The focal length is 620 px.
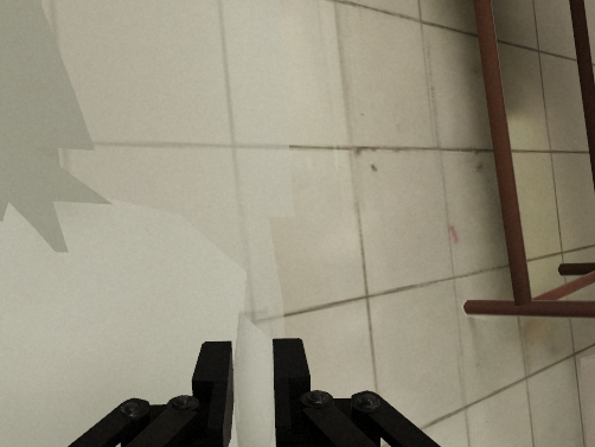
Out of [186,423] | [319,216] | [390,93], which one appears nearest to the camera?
[186,423]

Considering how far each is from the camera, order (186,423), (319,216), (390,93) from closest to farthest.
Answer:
(186,423) → (319,216) → (390,93)

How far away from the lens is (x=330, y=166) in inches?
55.51

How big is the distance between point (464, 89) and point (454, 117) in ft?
0.359

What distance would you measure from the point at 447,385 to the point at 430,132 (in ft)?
2.201

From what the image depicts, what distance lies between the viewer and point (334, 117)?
1436 millimetres

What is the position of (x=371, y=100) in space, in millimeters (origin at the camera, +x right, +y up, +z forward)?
(179, 300, 1535)

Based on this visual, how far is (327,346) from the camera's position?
135.3 centimetres

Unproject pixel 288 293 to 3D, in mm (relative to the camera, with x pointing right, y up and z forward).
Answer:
(-19, -144, 1287)

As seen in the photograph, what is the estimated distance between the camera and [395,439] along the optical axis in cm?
11.5

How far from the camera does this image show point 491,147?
1.915 metres

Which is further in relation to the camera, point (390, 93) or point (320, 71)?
point (390, 93)

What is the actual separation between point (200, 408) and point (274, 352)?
24mm

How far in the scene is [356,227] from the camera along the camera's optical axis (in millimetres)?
1453

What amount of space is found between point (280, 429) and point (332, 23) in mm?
1436

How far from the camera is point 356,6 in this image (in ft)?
5.009

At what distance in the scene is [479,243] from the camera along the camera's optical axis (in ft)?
5.970

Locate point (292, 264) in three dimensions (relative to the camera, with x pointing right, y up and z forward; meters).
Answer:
(-0.012, -0.086, 1.301)

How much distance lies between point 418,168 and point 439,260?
0.247 m

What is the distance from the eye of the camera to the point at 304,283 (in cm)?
132.0

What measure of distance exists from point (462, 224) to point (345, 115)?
1.734 feet

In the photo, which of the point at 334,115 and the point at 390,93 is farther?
the point at 390,93

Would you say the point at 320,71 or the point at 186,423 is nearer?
the point at 186,423
